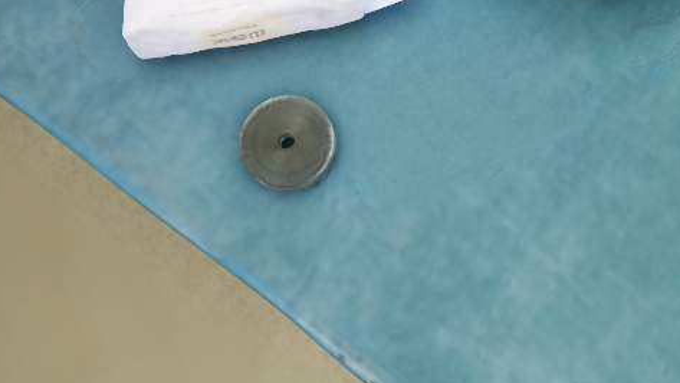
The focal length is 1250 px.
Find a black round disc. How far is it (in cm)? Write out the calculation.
Location: (309, 118)
Opposite edges: (287, 95), (287, 190)
Size in the image = 190 - 95 = 95 px
True size ≈ 8.9 cm
Depth = focal length · true size / size in the image = 1250 · 8.9 / 95 = 117.1 cm
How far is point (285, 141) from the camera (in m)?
1.166
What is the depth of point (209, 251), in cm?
114.3
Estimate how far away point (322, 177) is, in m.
1.155
